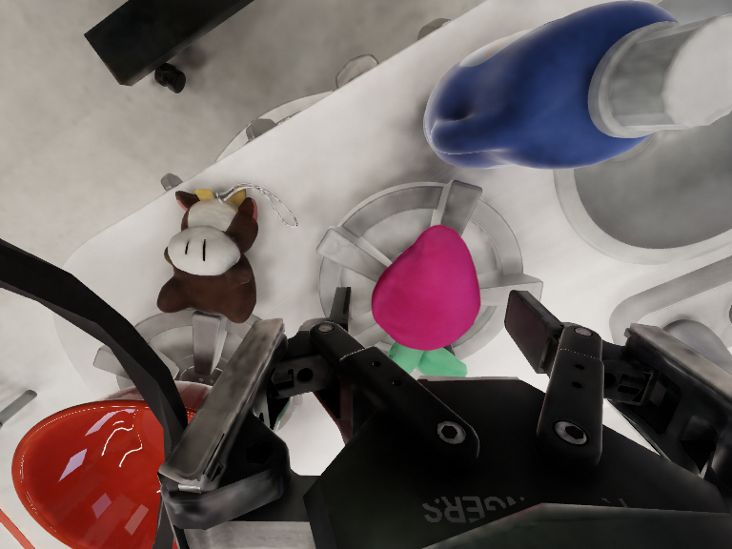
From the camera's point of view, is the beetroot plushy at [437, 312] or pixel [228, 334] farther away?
pixel [228, 334]

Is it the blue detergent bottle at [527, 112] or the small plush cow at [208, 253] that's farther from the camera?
the small plush cow

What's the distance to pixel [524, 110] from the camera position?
94 mm

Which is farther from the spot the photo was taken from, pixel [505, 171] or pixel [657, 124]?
pixel [505, 171]

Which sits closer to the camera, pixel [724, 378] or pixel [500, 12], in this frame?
pixel [724, 378]

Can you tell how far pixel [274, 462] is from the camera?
68 mm

